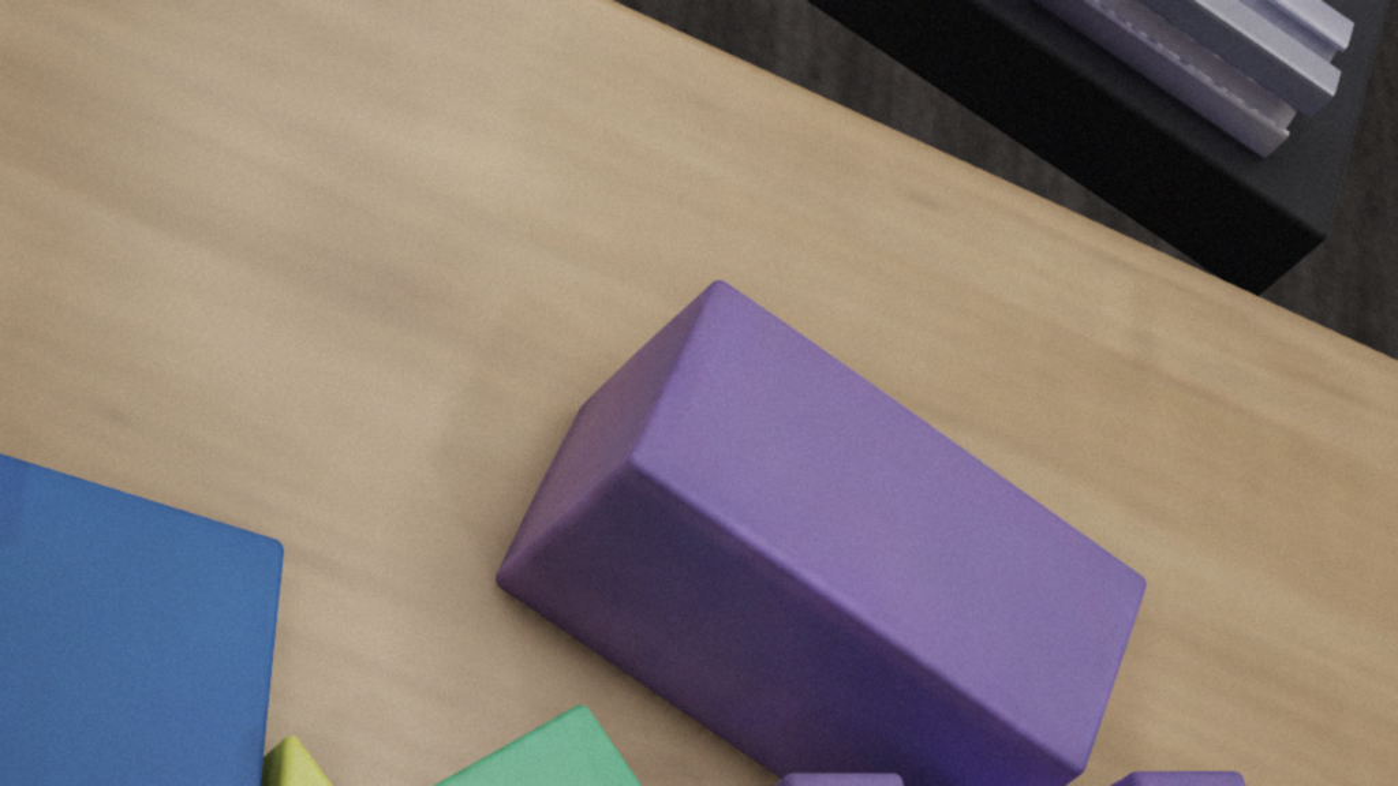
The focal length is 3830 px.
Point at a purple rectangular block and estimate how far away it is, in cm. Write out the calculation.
Pixel: (807, 591)
Edge pixels: (577, 410), (1088, 758)
Apparent size = sqrt((1088 - 577)**2 + (758 - 410)**2) = 618 px
Physical size ~ 8.6 cm
Depth = focal length * physical size / apparent size = 3830 * 8.6 / 618 = 53.3 cm
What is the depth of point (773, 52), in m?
2.077
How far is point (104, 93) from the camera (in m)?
0.538
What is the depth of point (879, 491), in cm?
52.0
